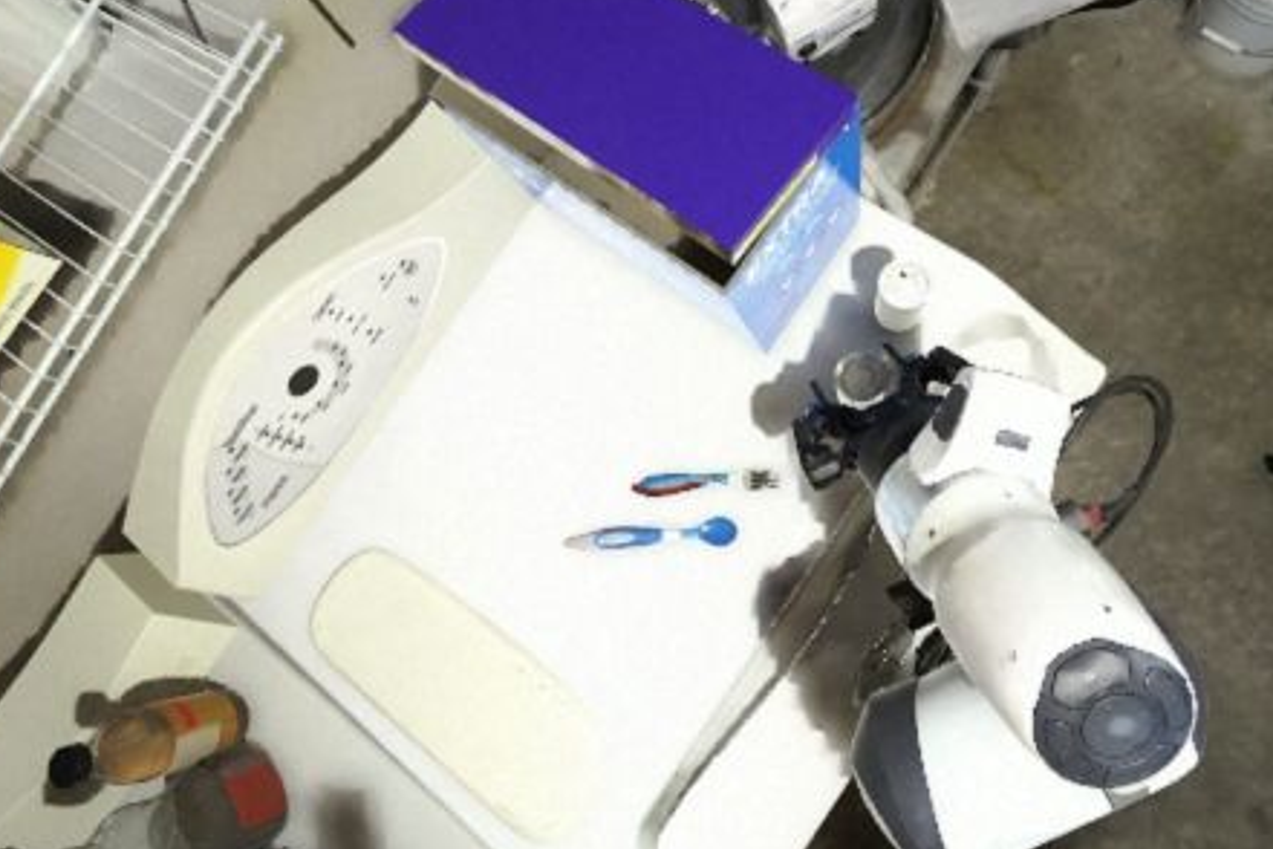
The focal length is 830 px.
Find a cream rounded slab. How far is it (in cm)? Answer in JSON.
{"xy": [474, 700], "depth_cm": 76.2}
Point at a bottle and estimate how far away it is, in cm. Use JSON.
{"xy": [194, 812], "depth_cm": 69.8}
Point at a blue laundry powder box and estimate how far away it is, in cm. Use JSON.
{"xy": [648, 140], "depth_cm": 51.8}
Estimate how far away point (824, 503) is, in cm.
73.7
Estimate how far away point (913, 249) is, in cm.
76.2
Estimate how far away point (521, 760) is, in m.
0.742
